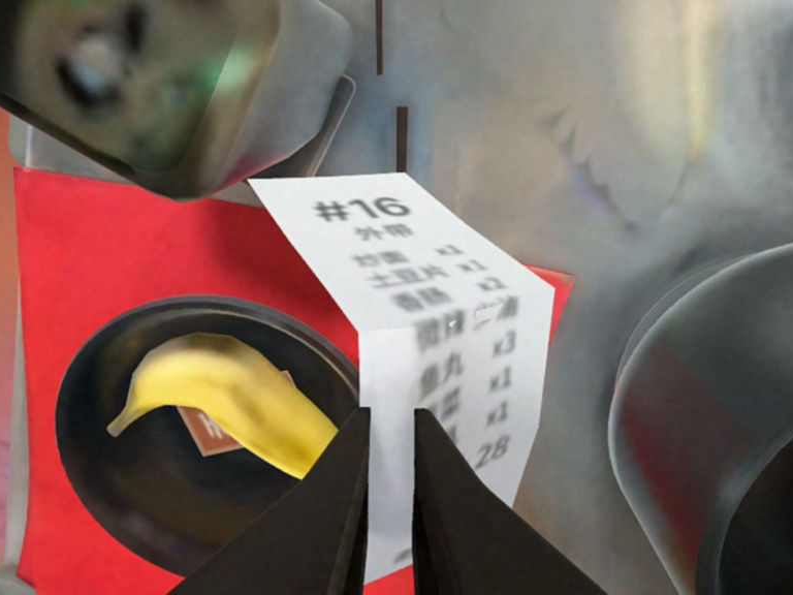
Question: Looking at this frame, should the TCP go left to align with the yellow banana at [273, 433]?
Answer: yes

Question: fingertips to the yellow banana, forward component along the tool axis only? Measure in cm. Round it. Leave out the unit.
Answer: 18

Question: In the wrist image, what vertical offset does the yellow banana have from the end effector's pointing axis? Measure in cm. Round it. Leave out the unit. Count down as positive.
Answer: 16

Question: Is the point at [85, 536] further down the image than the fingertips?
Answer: yes

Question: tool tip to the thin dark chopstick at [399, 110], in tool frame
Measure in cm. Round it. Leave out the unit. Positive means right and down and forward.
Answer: 0, -2, 24

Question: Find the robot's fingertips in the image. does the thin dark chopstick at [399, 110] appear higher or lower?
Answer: higher

